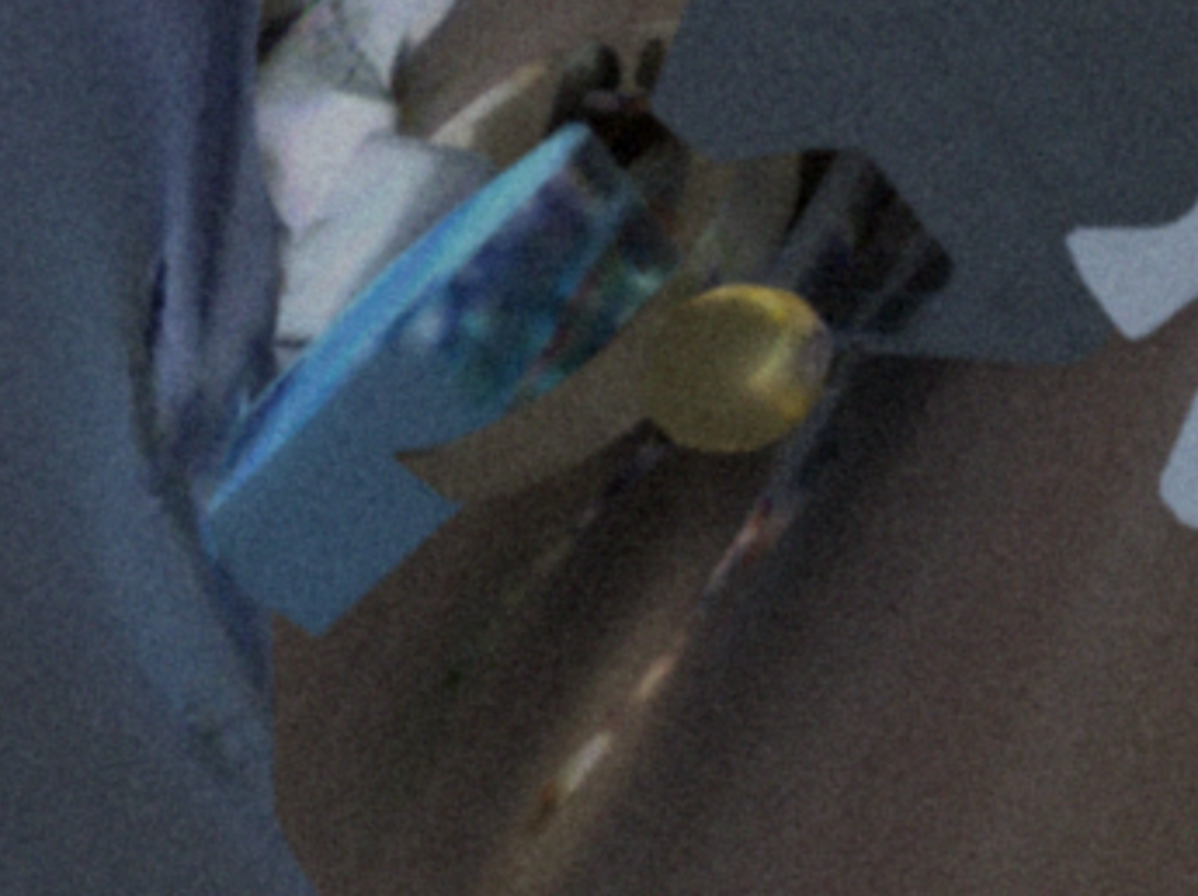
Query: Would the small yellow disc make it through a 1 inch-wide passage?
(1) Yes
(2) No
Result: 2
